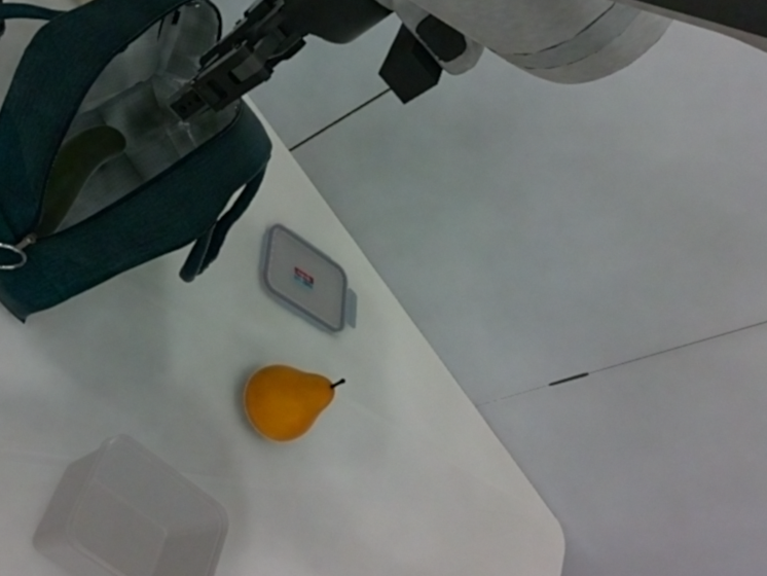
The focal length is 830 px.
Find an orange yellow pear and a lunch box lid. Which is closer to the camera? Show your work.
Orange yellow pear: at (278, 410), depth: about 72.5 cm
Lunch box lid: at (306, 271), depth: about 89.6 cm
Comparison: 72.5 < 89.6
Answer: orange yellow pear
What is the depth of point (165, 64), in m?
0.717
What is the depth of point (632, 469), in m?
0.992
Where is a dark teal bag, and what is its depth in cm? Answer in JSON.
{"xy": [130, 227], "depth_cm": 53.6}
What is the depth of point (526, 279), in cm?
92.6
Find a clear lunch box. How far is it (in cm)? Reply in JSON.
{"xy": [89, 532], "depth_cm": 60.1}
